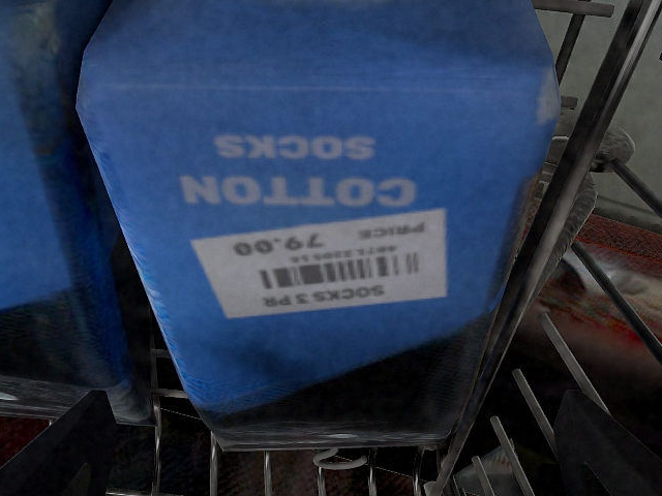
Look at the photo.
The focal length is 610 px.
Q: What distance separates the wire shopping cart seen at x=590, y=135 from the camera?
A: 14.2 cm
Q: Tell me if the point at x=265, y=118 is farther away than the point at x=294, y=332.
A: no
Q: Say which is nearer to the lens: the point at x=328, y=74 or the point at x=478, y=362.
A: the point at x=328, y=74
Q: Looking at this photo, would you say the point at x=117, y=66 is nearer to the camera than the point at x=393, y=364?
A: yes
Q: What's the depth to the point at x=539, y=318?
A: 18.1 cm
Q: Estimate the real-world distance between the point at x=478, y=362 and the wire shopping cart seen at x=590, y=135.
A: 6.8 cm
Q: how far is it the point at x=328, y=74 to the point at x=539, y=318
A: 11.0 cm
